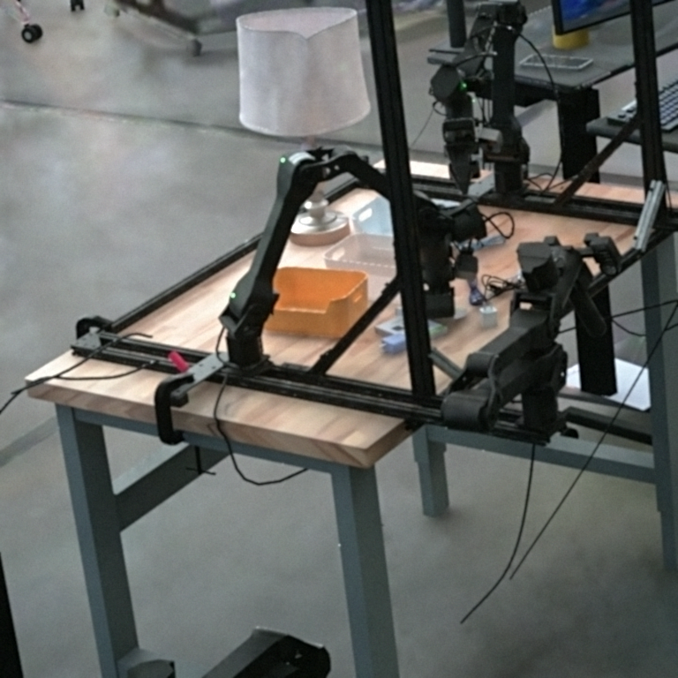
Estimate the true distance between point (669, 0) and point (605, 633).
A. 4.7ft
B. 7.4ft
A

How far does the camera sit from point (125, 381)?
A. 14.8ft
B. 33.9ft
C. 22.4ft
A

Identify the one closer to the camera: the black bundled cord located at (496, 290) or point (669, 0).
A. point (669, 0)
B. the black bundled cord located at (496, 290)
B

how far is it the white table lamp located at (322, 53) to the black bundled cord located at (496, 290)
A. 1.9ft
B. 4.1ft
C. 8.9ft
D. 0.9ft
A

Judging from the image, how far is point (518, 523) from point (125, 381)?
A. 1.2ft
B. 0.6ft
C. 2.4ft
D. 4.6ft
D

depth of point (518, 523)
A. 8.7ft
B. 18.4ft
B

Estimate the distance from the camera to the white table lamp located at (322, 53).
A. 72.5ft
B. 33.9ft
C. 155.1ft
D. 15.8ft
D

